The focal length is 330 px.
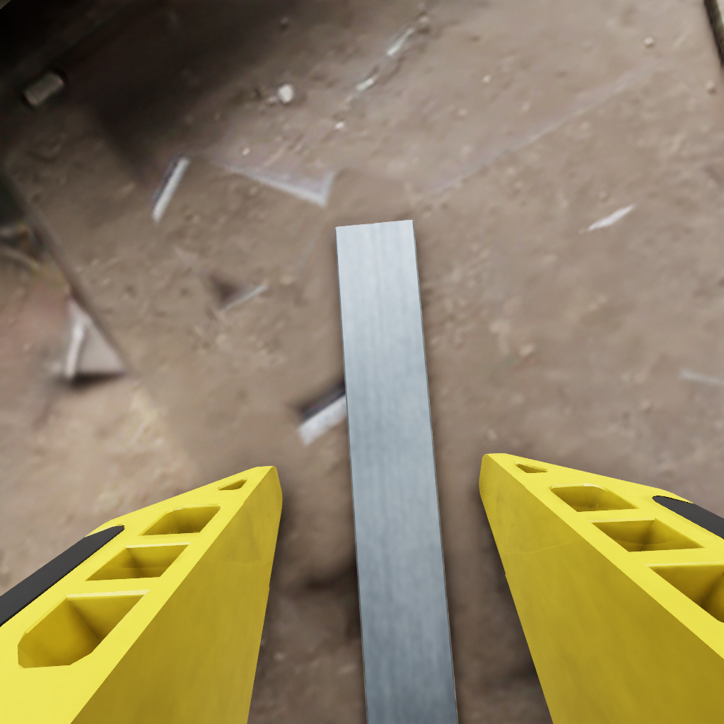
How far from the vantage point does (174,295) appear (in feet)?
0.346

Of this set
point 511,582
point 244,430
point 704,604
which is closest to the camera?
point 704,604

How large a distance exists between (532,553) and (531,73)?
0.452 ft

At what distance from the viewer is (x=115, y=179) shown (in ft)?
0.361

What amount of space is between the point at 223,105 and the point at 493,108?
0.088 meters

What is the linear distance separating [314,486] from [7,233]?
131 mm

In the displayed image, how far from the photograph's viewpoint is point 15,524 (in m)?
0.102

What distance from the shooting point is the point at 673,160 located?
0.329ft

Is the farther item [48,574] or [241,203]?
[241,203]

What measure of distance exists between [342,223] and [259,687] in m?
0.138

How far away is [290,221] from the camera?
0.105 meters

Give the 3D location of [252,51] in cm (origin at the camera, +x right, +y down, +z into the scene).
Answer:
(-3.7, -10.4, 11.1)

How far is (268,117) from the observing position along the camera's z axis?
0.358 ft

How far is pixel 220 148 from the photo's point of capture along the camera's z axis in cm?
10.9

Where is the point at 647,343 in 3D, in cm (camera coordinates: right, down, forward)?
(8.3, -0.5, 9.6)

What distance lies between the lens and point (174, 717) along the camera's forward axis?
4.4cm

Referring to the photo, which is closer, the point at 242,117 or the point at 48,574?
the point at 48,574
